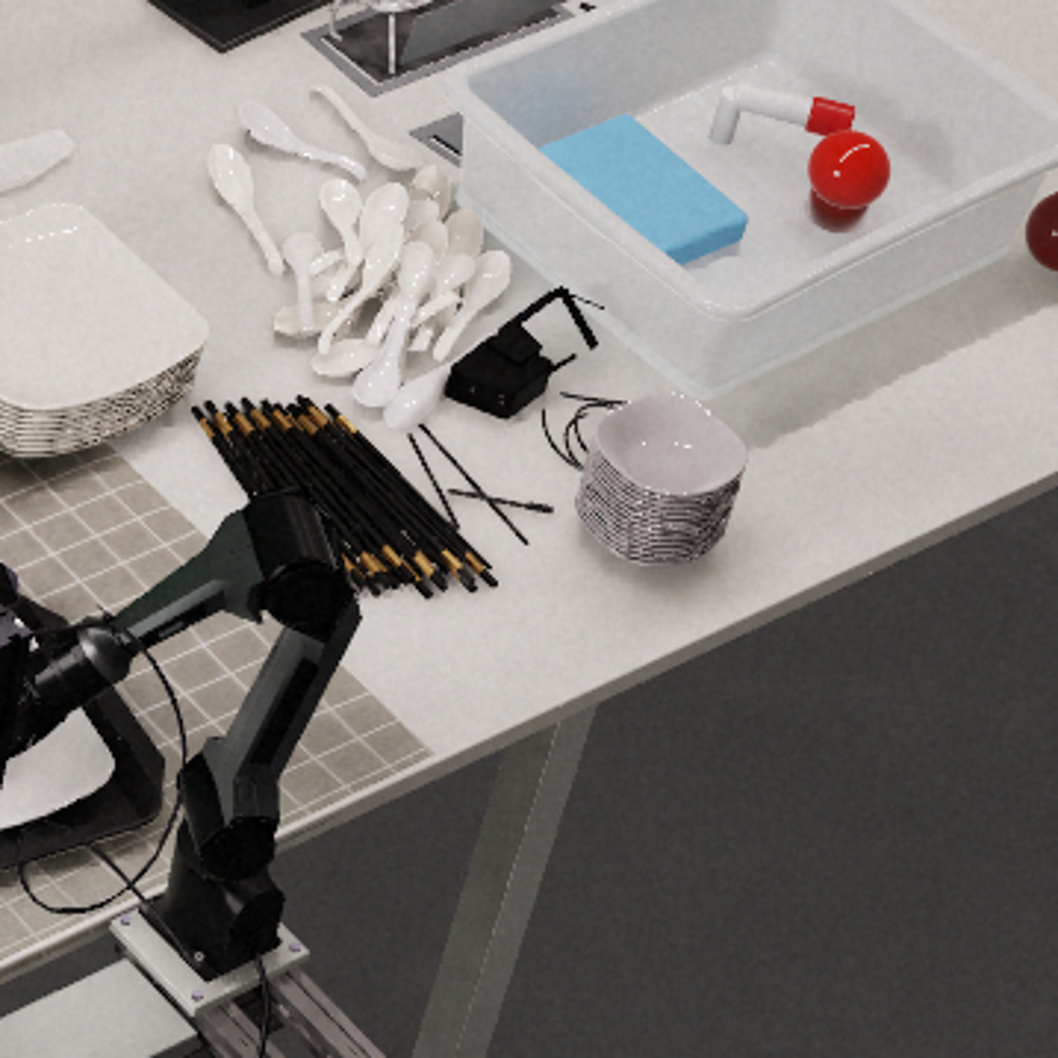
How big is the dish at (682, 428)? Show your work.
Actual size ≈ 11.2 cm
Opposite edges: (628, 404), (713, 489)
Size in the image = sqrt((713 - 628)^2 + (489 - 404)^2) = 120 px
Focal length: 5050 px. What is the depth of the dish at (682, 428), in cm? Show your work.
Distance from the camera = focal length * actual size / size in the image = 5050 * 11.2 / 120 = 471.3 cm
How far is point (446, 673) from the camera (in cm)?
437.2
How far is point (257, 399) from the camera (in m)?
4.598
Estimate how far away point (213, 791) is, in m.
4.019
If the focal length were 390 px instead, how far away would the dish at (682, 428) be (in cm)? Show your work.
Distance from the camera = focal length * actual size / size in the image = 390 * 11.2 / 120 = 36.4 cm
